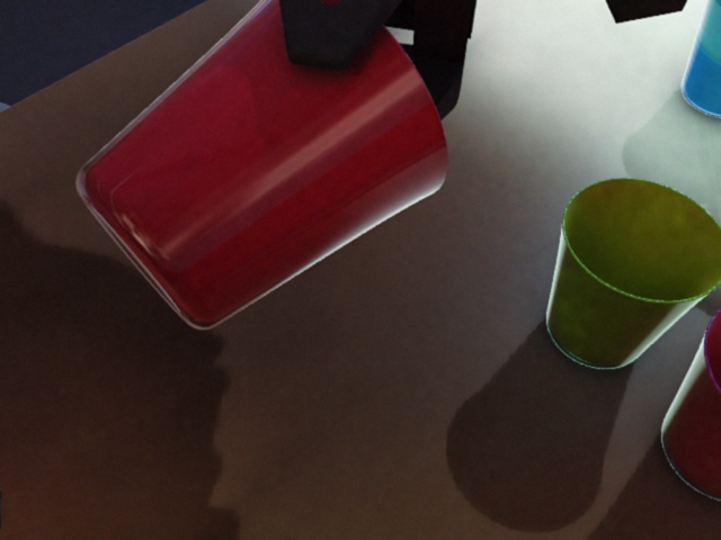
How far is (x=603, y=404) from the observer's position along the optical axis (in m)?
0.358

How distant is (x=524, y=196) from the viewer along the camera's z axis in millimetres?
448

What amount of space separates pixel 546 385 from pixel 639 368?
2.10 inches

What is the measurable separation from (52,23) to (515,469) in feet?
6.214

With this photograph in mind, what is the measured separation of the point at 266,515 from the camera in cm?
31.8

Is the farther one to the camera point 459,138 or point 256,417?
point 459,138

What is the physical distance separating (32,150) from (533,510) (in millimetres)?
388

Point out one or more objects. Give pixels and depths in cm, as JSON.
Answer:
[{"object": "green cup", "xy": [635, 272], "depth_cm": 37.7}, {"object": "crimson cup", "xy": [295, 154], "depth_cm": 16.7}]

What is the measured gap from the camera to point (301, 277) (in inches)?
15.88

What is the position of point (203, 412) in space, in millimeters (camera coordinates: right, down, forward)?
(-80, 73, 349)

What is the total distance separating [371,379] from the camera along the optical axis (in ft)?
1.191

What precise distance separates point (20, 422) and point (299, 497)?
14.6cm

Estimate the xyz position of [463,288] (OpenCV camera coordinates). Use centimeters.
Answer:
(6.1, 1.1, 40.1)

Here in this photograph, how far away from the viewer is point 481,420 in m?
0.350

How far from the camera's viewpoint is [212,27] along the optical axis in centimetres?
55.5

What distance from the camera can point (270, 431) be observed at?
0.344 m

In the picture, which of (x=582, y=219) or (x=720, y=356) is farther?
(x=582, y=219)
